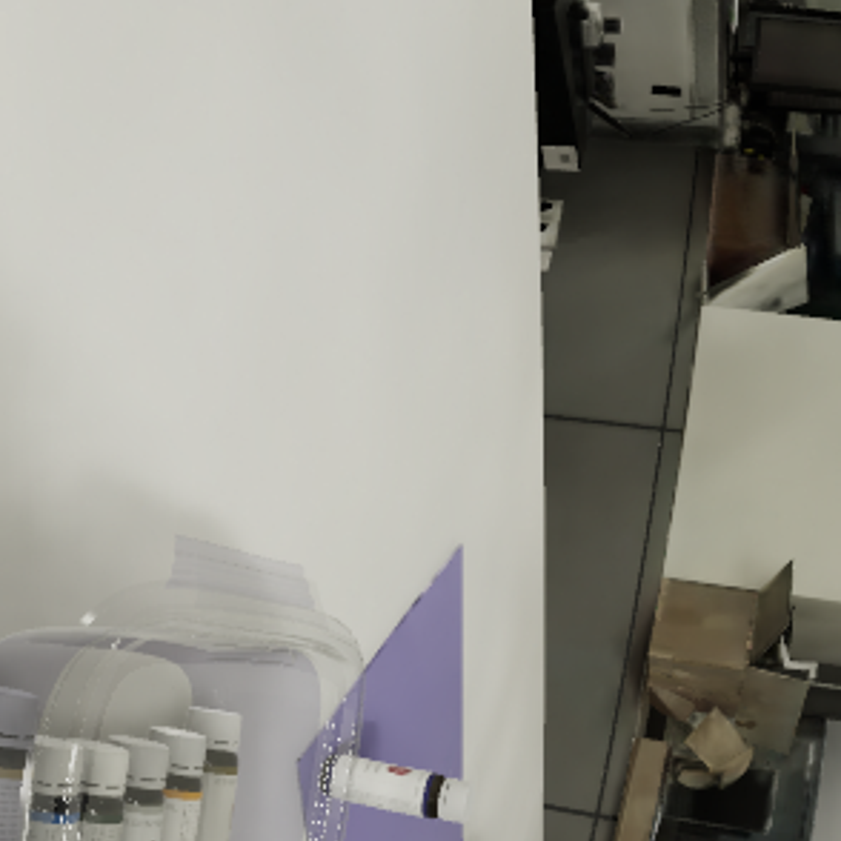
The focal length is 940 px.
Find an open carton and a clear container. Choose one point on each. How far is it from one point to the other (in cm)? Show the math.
Open carton: pixel (716, 645), depth ≈ 189.3 cm
Clear container: pixel (238, 679), depth ≈ 26.6 cm
Offset across the image ≈ 62.1 cm
Depth offset = 189.3 − 26.6 = 162.7 cm
Distance = √(offset across the image² + depth offset²) = √(62.1² + 162.7²) = 174.1 cm
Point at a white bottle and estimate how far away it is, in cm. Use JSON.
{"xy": [399, 782], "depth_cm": 46.5}
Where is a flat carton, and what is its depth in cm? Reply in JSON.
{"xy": [642, 810], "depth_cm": 178.8}
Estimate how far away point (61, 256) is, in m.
0.248
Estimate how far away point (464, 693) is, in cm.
74.6
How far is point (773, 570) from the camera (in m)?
1.944
